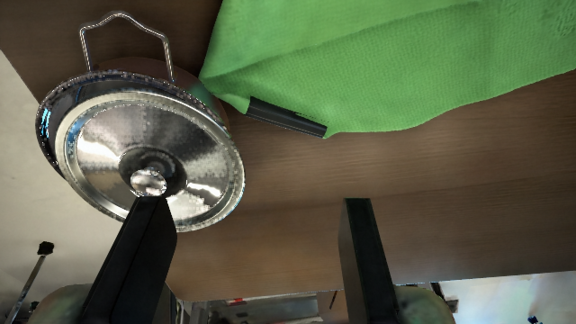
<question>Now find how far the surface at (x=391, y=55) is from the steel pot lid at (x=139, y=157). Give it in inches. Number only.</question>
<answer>5.6</answer>
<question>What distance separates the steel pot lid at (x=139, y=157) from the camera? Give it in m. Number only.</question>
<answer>0.173</answer>
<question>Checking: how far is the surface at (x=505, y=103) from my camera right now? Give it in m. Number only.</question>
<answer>0.201</answer>
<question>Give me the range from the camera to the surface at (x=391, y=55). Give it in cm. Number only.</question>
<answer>17.5</answer>
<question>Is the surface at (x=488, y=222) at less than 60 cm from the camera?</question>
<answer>yes</answer>
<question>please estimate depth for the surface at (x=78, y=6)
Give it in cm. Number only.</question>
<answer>15.3</answer>
